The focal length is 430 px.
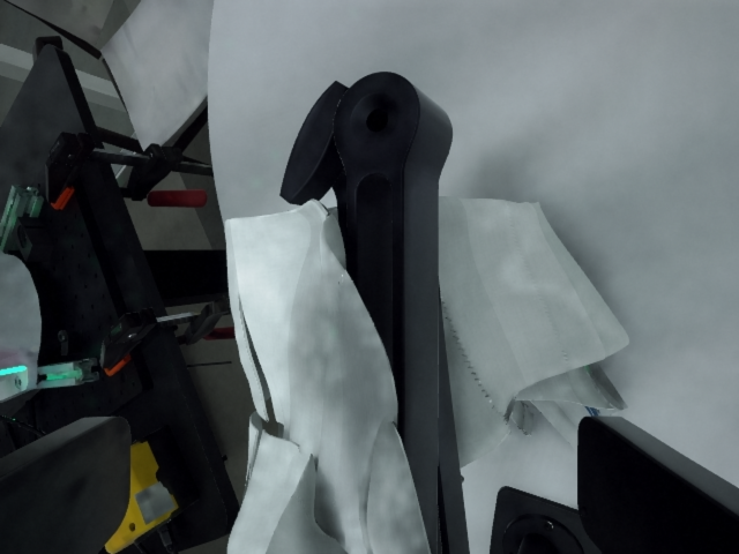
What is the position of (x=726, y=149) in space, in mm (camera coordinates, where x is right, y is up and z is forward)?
(220, 79, 265)

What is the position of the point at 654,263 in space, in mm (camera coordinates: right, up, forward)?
(189, 9, 287)

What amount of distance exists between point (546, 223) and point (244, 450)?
1498 millimetres

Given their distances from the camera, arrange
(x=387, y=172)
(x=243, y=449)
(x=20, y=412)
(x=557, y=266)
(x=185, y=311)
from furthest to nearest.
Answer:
(x=185, y=311) > (x=243, y=449) > (x=20, y=412) > (x=557, y=266) > (x=387, y=172)

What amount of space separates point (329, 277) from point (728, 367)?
300mm

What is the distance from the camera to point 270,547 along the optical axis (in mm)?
83

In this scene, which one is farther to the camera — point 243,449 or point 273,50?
point 243,449

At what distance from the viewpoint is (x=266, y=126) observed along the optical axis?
0.455 metres

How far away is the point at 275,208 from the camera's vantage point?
1.487 feet

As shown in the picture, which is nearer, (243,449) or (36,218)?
(36,218)

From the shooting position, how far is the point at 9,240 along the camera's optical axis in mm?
519

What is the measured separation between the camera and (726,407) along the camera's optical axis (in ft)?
0.886

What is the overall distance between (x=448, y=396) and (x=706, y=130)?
24.4cm

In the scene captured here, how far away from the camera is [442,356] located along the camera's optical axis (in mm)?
181

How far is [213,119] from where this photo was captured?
49.6 cm

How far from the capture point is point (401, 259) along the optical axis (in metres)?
0.108

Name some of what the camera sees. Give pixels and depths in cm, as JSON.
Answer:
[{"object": "white cloth towel", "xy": [365, 479], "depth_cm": 6.8}]

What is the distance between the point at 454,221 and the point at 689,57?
205 mm
